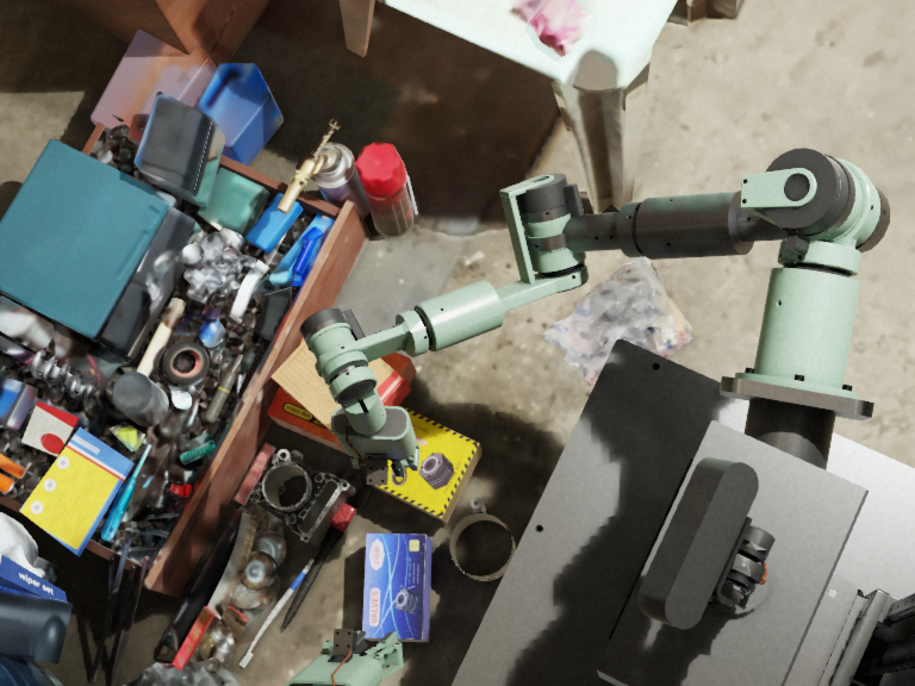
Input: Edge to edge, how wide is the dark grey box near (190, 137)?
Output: 0.4 ft
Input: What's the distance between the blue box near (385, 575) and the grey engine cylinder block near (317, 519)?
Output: 0.4 ft
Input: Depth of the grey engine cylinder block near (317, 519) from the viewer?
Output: 7.3 ft
